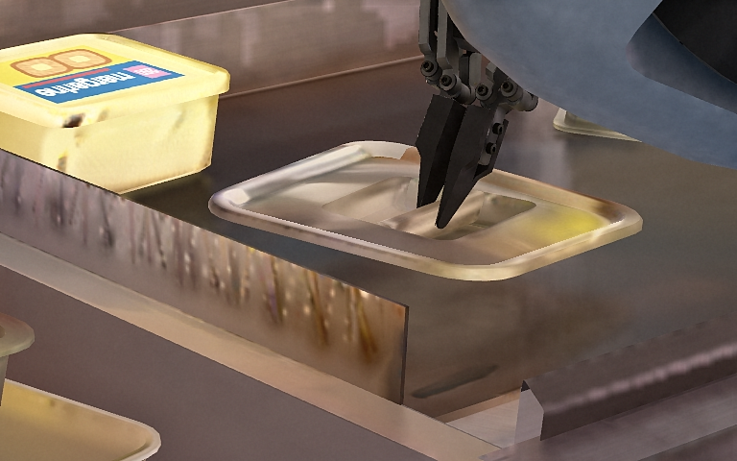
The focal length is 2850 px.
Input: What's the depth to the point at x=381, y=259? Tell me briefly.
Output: 1.28 metres.
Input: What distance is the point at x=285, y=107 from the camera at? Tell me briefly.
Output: About 1.63 metres from the camera.
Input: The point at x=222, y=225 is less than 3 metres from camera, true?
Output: Yes.
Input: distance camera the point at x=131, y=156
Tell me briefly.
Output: Roughly 1.45 metres from the viewpoint.
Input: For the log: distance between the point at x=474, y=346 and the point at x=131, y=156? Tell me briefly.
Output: Straight line: 0.25 metres.
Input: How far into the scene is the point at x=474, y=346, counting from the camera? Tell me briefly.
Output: It's 1.28 metres away.
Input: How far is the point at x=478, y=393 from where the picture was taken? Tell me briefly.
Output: I'd estimate 1.22 metres.
